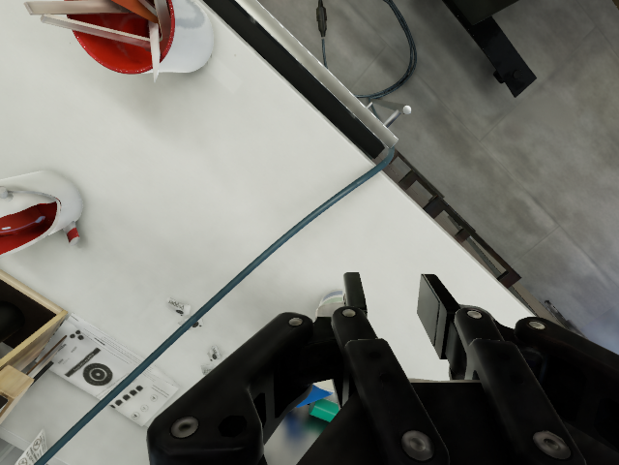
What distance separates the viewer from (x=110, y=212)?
488 millimetres

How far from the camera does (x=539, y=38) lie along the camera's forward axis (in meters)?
1.088

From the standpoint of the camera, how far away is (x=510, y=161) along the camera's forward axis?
4.041 ft

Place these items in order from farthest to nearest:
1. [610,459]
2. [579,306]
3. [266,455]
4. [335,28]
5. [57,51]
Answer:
[579,306] > [335,28] > [266,455] > [57,51] > [610,459]

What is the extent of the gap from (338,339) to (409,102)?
48.48 inches

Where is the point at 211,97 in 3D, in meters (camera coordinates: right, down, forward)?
(-0.115, -0.158, 0.421)

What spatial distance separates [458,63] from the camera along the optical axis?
3.729 ft

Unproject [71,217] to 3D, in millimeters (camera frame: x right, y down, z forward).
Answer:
(-305, -19, 469)

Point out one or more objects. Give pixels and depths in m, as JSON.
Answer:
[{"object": "mug", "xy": [185, 14], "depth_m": 0.318}, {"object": "white stirrer", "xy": [156, 43], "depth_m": 0.308}, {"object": "power cord", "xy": [28, 457], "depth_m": 0.467}]

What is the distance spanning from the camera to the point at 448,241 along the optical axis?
1.504 ft

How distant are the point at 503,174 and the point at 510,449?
137.9cm

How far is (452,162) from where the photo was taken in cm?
125.2

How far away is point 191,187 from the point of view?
1.523 ft

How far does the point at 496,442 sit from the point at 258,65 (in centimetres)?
41.6

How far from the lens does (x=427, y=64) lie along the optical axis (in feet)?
3.764

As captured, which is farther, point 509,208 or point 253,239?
point 509,208

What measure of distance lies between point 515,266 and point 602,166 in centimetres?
46.4

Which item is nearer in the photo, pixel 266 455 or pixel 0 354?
pixel 266 455
